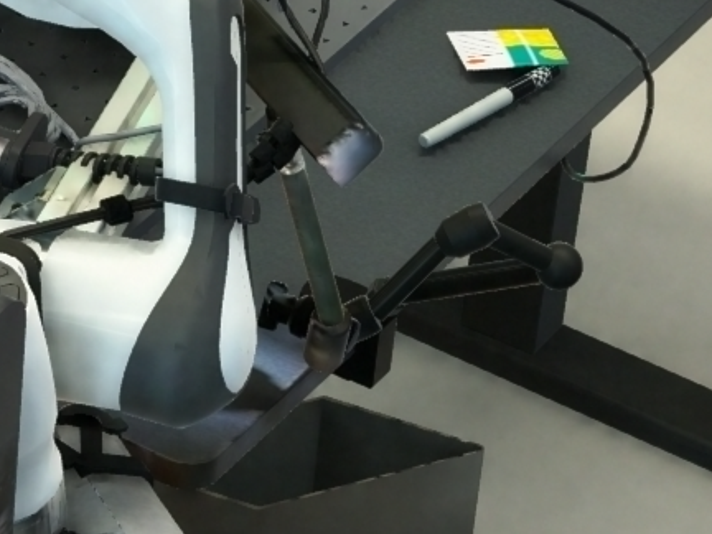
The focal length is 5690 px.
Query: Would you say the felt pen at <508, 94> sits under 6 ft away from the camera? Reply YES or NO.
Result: NO.
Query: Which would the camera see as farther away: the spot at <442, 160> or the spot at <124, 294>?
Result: The spot at <442, 160>.
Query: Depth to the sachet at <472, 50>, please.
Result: Around 12.5 ft.
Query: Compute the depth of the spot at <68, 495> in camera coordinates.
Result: Around 10.6 ft.
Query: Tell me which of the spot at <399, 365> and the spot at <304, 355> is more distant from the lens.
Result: The spot at <399, 365>.
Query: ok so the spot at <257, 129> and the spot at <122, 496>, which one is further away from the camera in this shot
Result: The spot at <257, 129>.
